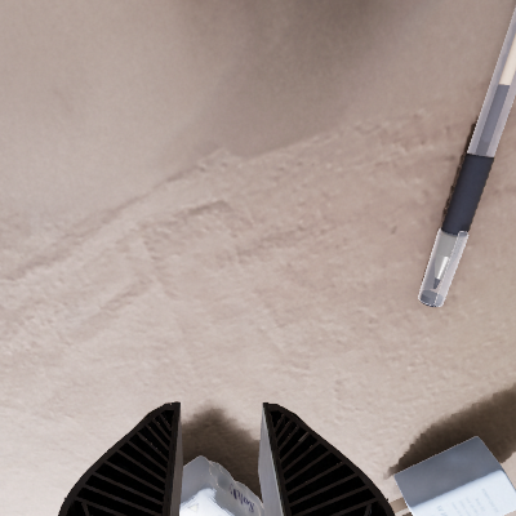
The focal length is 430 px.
| the gel pen at (459, 212) horizontal side vs hand | Right |
| distance from fingertips to pixel (320, 356) | 9 cm |
| pixel (492, 257) side-to-side offset relative to the gripper | Right by 12 cm |
| pixel (492, 257) along-axis offset from the jaw tips | 7 cm |
| vertical end effector jog to the gel pen at (459, 212) in wrist frame | Up by 6 cm |
